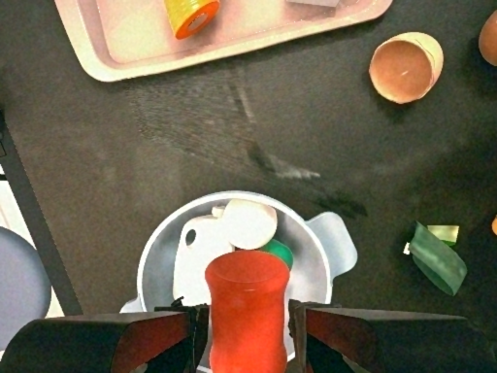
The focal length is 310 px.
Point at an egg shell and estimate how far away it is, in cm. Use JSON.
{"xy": [398, 71], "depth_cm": 22.6}
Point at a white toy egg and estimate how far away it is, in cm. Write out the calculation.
Location: (254, 231)
Opposite edges: (222, 219), (275, 230)
Apparent size = sqrt((275 - 222)^2 + (230 - 219)^2) = 54 px
Physical size: about 3.6 cm
Distance from the camera = focal length * physical size / apparent size = 310 * 3.6 / 54 = 20.7 cm
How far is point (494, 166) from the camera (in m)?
0.236
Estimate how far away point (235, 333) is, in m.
0.109
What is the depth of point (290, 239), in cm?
23.6
